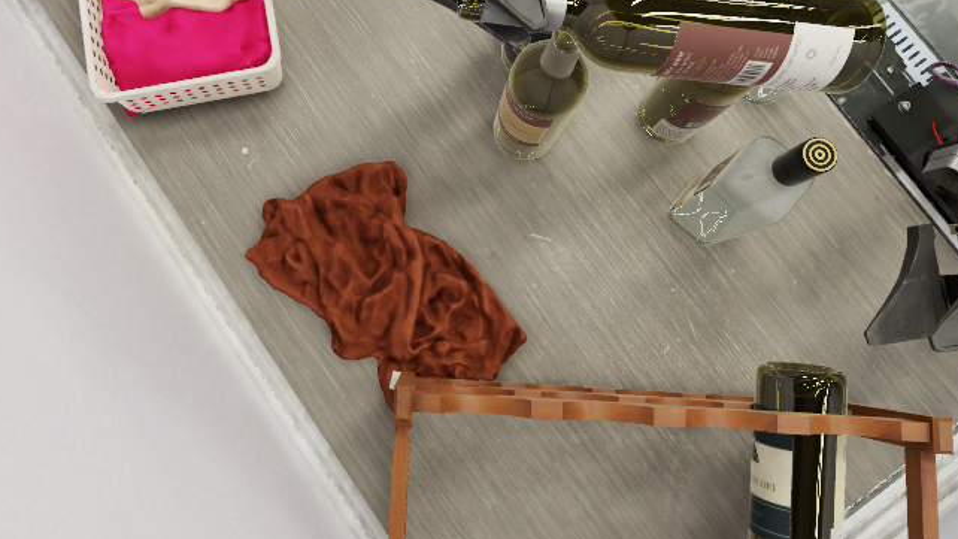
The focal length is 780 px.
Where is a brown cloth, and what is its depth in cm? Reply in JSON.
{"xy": [397, 281], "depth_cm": 85.3}
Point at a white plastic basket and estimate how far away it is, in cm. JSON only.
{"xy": [108, 91], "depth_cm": 87.5}
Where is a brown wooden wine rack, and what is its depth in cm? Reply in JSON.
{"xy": [617, 406], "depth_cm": 63.0}
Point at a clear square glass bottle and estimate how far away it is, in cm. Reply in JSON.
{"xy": [752, 181], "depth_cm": 70.2}
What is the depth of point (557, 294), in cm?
88.9
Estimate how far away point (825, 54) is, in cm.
52.9
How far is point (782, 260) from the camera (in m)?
0.892
